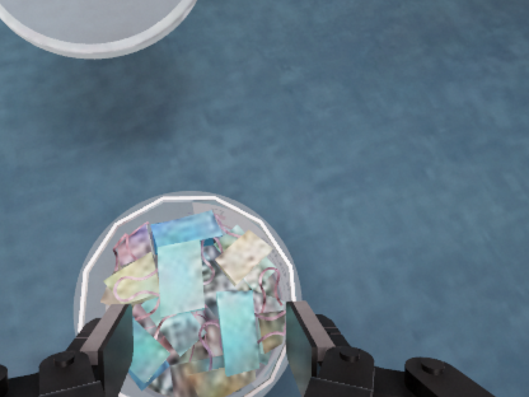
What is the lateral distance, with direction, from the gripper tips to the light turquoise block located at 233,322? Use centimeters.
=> right 1.0
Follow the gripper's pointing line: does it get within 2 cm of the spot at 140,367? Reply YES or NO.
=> NO
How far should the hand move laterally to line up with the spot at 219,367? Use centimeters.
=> right 0.4
